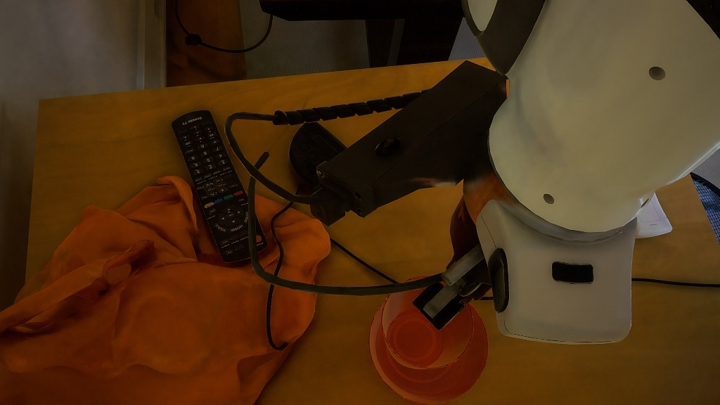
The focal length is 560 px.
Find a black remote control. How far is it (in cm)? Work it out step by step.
Position in the image: (202, 166)
Endpoints: (196, 193), (239, 178)
Apparent size = sqrt((239 - 196)^2 + (193 - 178)^2) = 46 px
Real size ≈ 4.9 cm
Distance = focal length * real size / apparent size = 560 * 4.9 / 46 = 59.7 cm
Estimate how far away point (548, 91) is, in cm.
22.8
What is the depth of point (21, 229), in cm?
75.8
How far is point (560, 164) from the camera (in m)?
0.24
